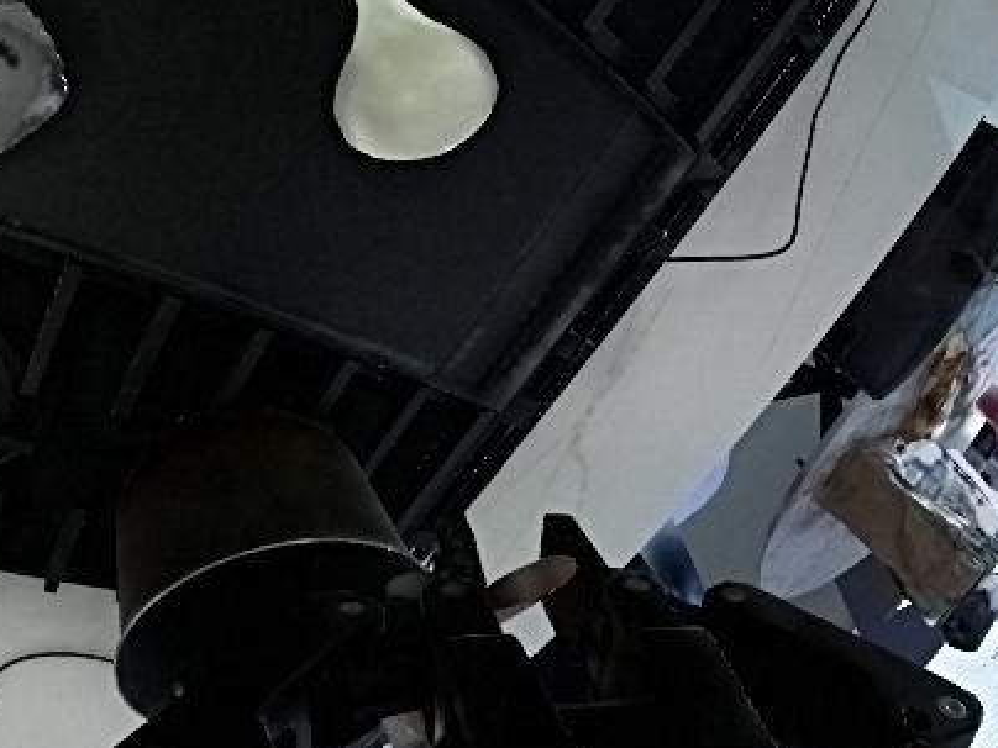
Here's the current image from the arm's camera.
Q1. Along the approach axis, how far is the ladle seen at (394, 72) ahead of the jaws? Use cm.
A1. 20.5 centimetres

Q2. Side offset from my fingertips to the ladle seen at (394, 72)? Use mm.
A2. Left by 19 millimetres

